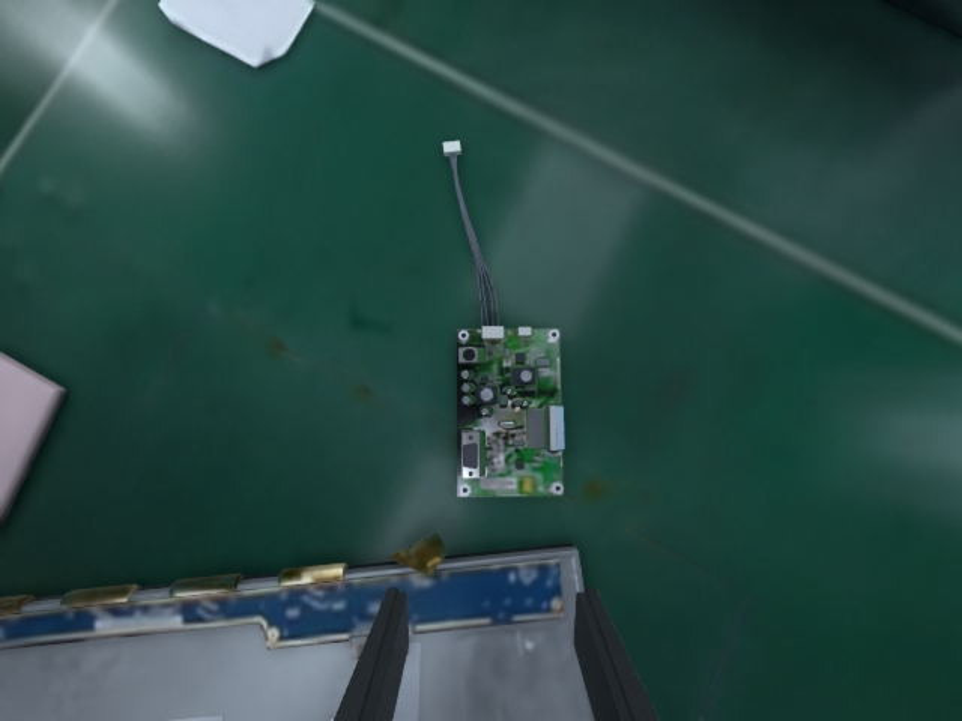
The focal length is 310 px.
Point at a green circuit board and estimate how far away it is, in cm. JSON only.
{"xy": [498, 452], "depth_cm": 20.8}
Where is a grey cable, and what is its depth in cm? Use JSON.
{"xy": [450, 149], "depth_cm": 22.2}
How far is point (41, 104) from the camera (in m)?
0.231
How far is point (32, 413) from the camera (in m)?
0.205
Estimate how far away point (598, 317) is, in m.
0.218
